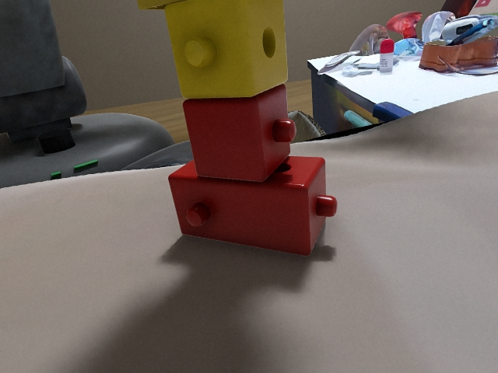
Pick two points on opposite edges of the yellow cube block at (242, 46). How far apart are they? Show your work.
Physical size ≈ 4.7 cm
Edges: (172, 50), (286, 45)
Size in the image = √((286 − 172)² + (50 − 45)²) = 114 px
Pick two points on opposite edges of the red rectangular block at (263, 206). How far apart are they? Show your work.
Physical size ≈ 7.8 cm
Edges: (175, 206), (337, 206)
Size in the image = 337 − 175 = 162 px
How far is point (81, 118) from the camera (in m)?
0.91
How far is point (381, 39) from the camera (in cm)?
106.8
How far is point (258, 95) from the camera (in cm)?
12.4
